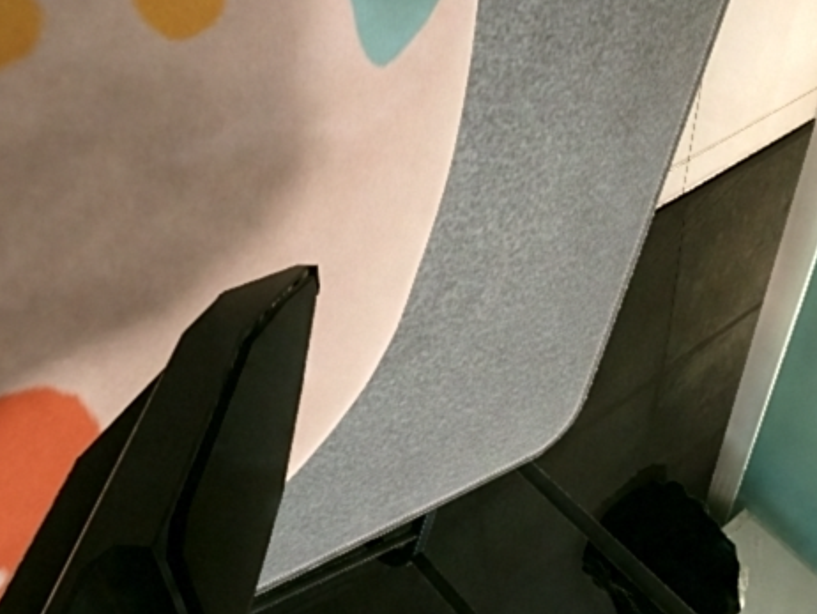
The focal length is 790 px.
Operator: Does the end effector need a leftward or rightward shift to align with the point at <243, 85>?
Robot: Left.
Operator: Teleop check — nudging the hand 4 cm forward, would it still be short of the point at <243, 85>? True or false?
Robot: False.
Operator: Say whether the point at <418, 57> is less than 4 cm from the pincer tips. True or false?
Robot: False.
